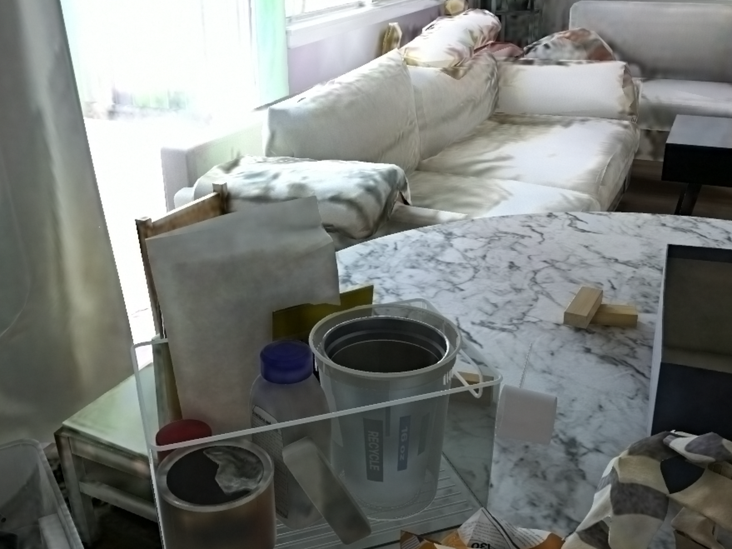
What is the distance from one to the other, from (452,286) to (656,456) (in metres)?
0.49

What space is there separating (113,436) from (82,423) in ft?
0.28

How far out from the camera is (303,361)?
1.986 ft

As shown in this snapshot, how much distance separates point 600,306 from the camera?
97.6cm

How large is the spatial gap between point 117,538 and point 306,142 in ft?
3.49

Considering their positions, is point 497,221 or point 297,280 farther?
point 497,221

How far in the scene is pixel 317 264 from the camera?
0.64 metres

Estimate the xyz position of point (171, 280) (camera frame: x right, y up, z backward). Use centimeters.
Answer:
(-14.5, -0.4, -62.9)

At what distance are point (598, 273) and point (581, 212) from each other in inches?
9.62

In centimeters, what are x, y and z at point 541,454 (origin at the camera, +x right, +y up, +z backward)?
(15.2, -15.5, -74.2)

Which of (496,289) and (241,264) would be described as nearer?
(241,264)

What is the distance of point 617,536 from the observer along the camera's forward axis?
22.51 inches

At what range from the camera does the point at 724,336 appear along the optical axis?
89.0 centimetres

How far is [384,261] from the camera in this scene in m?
1.15

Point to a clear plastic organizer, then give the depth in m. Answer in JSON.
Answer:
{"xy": [339, 484], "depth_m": 0.599}

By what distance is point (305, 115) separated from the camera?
2.22 meters

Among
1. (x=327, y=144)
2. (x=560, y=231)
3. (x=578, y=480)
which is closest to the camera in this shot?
(x=578, y=480)

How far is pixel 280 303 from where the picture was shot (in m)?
0.65
